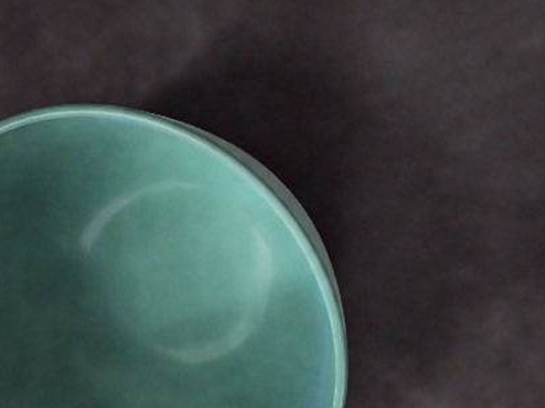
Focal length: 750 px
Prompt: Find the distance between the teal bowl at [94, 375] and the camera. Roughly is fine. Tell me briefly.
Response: It's roughly 24 cm from the lens.

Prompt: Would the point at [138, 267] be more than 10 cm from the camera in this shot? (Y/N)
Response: Y

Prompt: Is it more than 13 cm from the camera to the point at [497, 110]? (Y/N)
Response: Y

